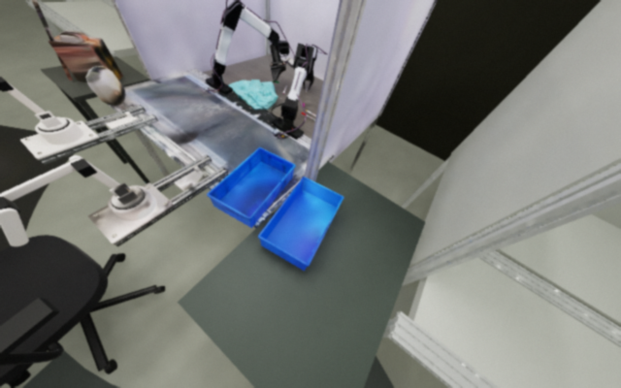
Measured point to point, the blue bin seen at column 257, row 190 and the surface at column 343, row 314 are 0.58m apart.
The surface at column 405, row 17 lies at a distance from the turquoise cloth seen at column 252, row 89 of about 0.92m.
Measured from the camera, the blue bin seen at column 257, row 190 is 0.86m away.
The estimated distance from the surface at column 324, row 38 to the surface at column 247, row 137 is 1.07m.
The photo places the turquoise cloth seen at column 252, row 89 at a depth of 1.29m.
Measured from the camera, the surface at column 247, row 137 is 1.06m away.
